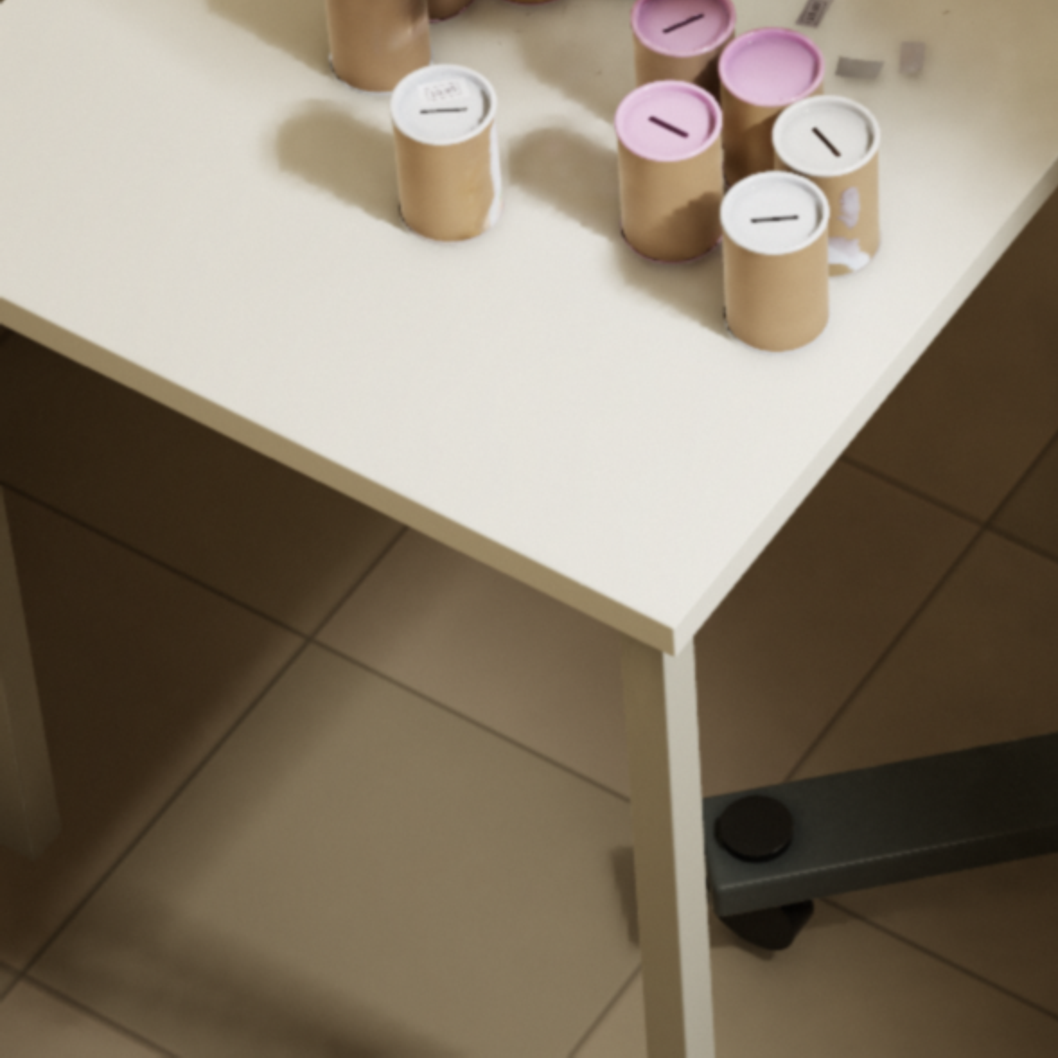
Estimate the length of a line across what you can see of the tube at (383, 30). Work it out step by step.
Real size ~ 7.0 cm
Opposite edges: (328, 37), (428, 26)
Size in the image = sqrt((428 - 328)**2 + (37 - 26)**2) = 101 px
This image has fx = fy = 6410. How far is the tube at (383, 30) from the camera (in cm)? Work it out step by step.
Distance = focal length * real size / size in the image = 6410 * 7.0 / 101 = 444.3 cm
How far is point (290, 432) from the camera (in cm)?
426.1
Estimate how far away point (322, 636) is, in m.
5.106
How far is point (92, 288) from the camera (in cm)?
434.7
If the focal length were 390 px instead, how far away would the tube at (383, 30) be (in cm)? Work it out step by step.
Distance = focal length * real size / size in the image = 390 * 7.0 / 101 = 27.0 cm
